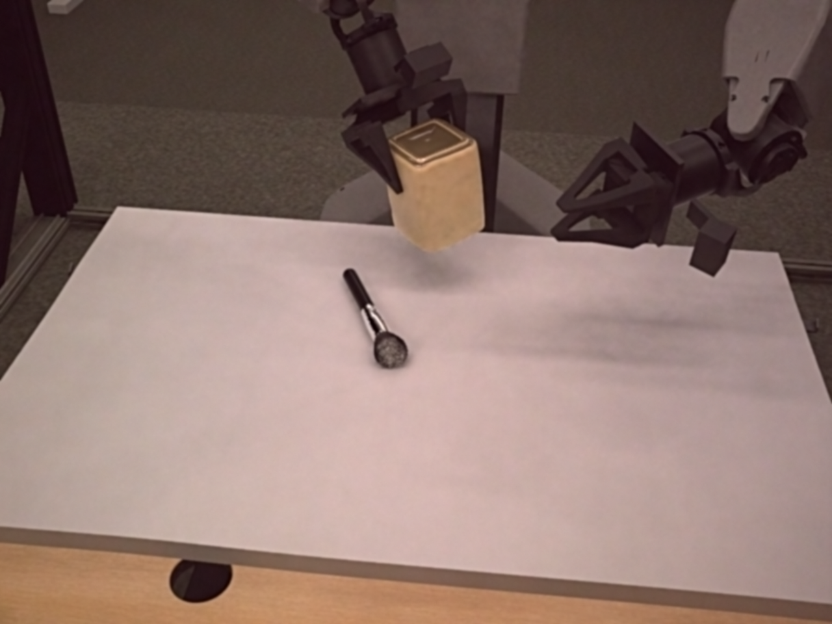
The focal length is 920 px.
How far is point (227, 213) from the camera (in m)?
2.326
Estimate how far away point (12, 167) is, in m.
2.001
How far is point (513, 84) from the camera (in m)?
1.169
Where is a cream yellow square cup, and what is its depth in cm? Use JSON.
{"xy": [453, 158], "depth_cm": 91.6}
